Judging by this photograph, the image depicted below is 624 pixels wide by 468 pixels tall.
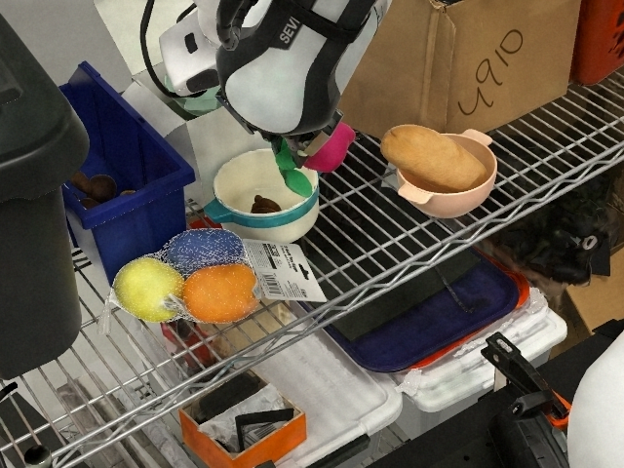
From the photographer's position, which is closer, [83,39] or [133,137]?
[133,137]

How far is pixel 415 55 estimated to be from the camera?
124.1cm

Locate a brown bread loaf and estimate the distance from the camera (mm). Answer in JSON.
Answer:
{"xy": [399, 147], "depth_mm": 1185}

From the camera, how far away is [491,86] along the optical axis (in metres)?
1.29

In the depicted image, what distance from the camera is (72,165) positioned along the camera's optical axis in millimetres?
916

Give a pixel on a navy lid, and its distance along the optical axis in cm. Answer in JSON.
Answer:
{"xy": [440, 319], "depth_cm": 160.2}

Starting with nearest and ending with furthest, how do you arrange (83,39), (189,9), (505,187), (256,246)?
(189,9) < (256,246) < (505,187) < (83,39)

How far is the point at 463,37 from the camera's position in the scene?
1.21 m

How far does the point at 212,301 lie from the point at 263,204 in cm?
18.0

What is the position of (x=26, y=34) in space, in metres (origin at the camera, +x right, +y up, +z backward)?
(-0.554, 0.387, -1.979)

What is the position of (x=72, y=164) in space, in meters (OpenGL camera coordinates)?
(-0.215, 0.063, -0.916)

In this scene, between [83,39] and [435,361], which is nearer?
[435,361]

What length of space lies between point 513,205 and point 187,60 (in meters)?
0.50

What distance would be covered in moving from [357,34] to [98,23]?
58.67 inches

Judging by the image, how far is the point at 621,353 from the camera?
0.43 meters

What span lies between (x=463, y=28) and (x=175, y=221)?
41.0 centimetres

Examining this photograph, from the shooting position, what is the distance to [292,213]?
45.85 inches

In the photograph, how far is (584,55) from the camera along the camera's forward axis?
4.507 feet

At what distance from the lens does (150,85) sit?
1.27 m
